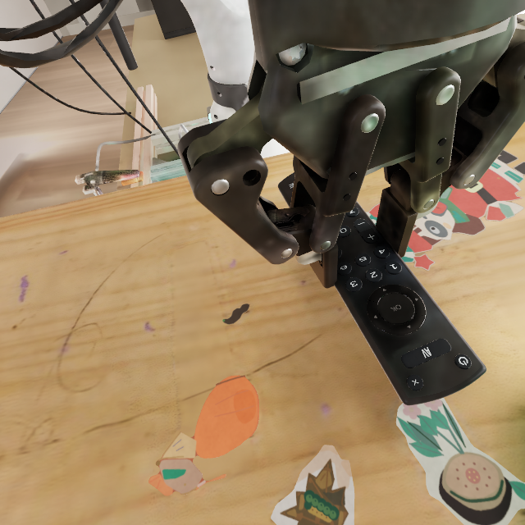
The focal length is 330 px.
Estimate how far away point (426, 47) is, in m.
0.091
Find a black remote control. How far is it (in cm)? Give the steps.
Pixel: (409, 332)
Edges: (361, 333), (423, 285)
Size in the image = sqrt((423 - 361)^2 + (333 - 285)^2) = 78 px
Physical size ≈ 3.9 cm
Distance = focal length * physical size / size in the image = 330 * 3.9 / 78 = 16.5 cm
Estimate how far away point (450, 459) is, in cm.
16.5
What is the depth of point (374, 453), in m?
0.171
